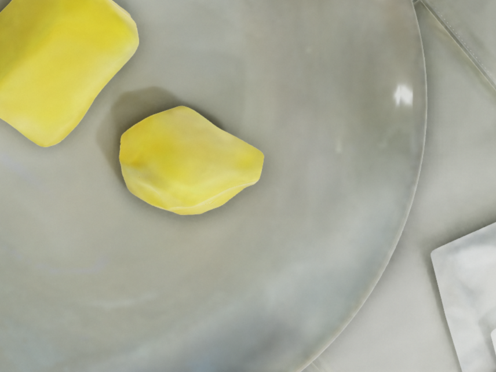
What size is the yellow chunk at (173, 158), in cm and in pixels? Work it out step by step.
True span ≈ 4.1 cm
Opposite edges: (127, 130), (234, 195)
Span in the image = √((234 - 127)² + (195 - 130)²) = 125 px
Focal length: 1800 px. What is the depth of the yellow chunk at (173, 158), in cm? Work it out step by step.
Depth = focal length × true span / span in the image = 1800 × 4.1 / 125 = 59.0 cm
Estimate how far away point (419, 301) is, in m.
0.63
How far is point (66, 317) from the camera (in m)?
0.59
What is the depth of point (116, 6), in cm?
59.0
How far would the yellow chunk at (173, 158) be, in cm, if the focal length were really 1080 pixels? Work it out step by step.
Depth = focal length × true span / span in the image = 1080 × 4.1 / 125 = 35.4 cm
